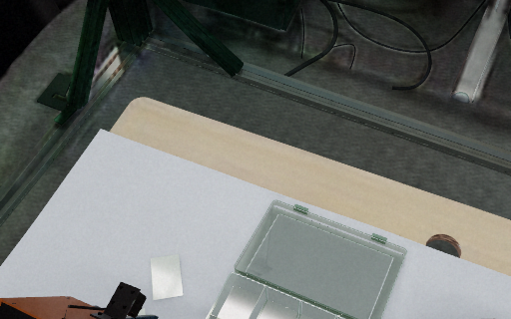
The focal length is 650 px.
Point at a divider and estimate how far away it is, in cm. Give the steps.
Pixel: (170, 268)
Edges: (151, 278), (180, 275)
Apparent size = √((180 - 151)² + (278 - 275)²) = 29 px
Real size ≈ 3.9 cm
Distance from the camera = focal length · real size / apparent size = 650 · 3.9 / 29 = 87.4 cm
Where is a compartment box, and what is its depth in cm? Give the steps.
Pixel: (281, 245)
Edges: (239, 257), (384, 311)
Apparent size = √((384 - 239)² + (311 - 257)²) = 155 px
Real size ≈ 20.1 cm
Distance from the camera = focal length · real size / apparent size = 650 · 20.1 / 155 = 84.3 cm
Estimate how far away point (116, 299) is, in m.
0.640
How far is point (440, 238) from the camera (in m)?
0.946
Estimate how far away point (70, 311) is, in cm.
62.3
